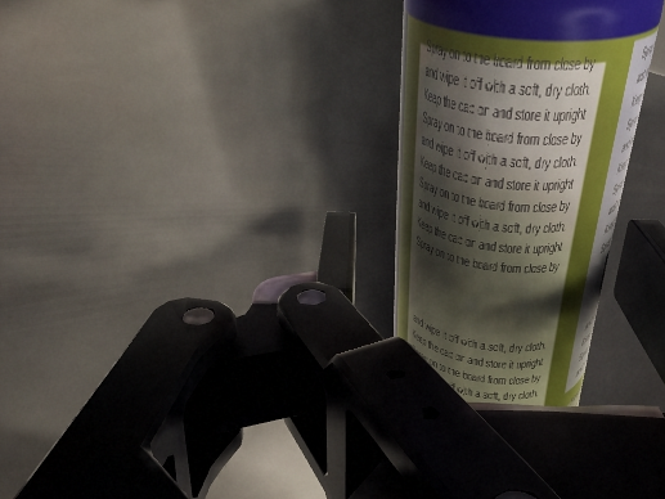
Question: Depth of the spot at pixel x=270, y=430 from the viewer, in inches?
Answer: 7.8 in

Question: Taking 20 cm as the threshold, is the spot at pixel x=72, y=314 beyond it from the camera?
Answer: No

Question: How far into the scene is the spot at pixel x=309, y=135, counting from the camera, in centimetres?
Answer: 18.0 cm

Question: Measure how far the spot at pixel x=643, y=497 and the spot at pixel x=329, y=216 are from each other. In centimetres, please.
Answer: 9.2 cm

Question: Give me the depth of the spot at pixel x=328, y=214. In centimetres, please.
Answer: 16.0 cm

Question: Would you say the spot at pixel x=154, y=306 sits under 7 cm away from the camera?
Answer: No

